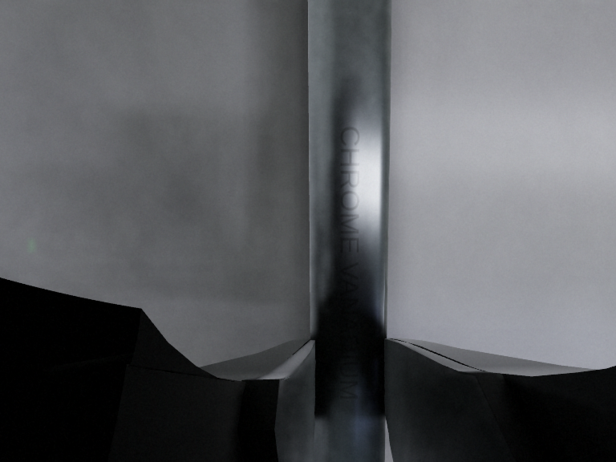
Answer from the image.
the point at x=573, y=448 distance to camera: 1.2 inches
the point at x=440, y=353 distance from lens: 2.4 inches
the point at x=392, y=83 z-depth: 4.7 inches
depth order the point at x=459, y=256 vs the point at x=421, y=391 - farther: the point at x=459, y=256
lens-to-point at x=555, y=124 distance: 4.7 inches
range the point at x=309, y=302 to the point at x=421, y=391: 2.8 inches
